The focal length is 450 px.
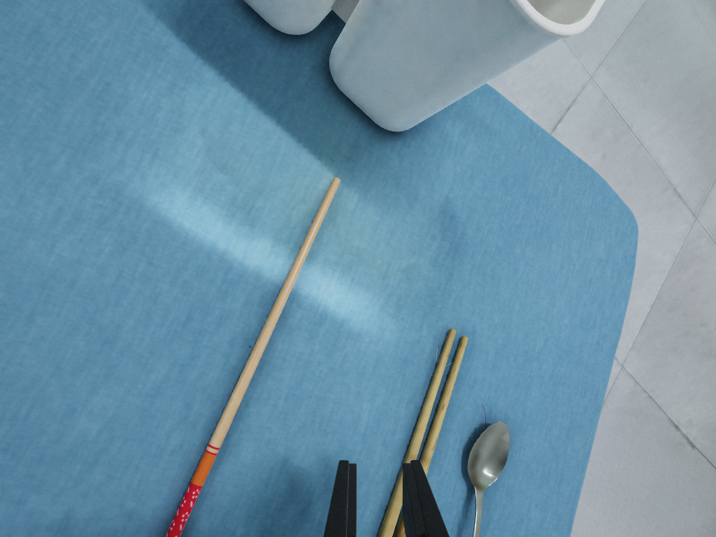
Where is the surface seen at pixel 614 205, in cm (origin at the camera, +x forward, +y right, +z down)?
(33.3, 19.1, -4.7)

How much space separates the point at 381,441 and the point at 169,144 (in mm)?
188

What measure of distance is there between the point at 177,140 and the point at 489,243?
0.190 metres

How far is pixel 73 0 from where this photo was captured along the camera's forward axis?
0.203 m

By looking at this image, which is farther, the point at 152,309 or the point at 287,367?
the point at 287,367

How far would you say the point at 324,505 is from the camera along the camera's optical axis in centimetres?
22.9

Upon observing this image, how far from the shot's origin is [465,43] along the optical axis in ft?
0.566

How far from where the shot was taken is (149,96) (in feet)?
0.697

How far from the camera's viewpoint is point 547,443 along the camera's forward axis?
28.9 centimetres

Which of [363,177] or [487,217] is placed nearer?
[363,177]

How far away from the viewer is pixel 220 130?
0.736ft

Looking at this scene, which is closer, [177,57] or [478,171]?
[177,57]

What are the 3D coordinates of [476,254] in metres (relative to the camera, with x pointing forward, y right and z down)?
(0.280, 0.074, -0.009)

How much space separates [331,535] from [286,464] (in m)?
0.092

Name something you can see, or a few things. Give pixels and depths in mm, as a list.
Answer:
- red floral chopstick (193, 493): 200 mm
- plain bamboo chopstick (427, 404): 252 mm
- silver spoon (491, 457): 268 mm

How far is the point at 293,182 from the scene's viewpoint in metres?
0.237

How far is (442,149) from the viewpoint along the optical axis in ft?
0.907

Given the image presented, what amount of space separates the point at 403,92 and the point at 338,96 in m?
0.048
